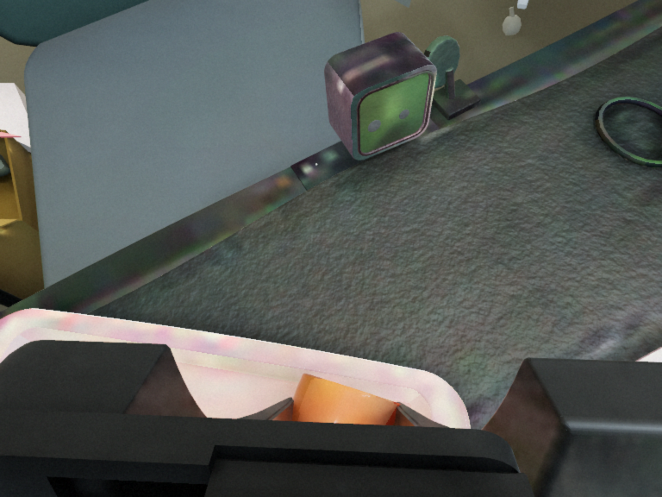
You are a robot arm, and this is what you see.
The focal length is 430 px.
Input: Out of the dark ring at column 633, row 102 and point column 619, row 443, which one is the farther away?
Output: dark ring at column 633, row 102
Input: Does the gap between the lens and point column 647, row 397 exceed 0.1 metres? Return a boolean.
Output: False
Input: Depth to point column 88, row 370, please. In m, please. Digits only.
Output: 0.049
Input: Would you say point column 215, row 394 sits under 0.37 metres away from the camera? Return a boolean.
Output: True
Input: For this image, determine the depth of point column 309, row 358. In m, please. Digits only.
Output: 0.187
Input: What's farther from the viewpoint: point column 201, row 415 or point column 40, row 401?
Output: point column 201, row 415
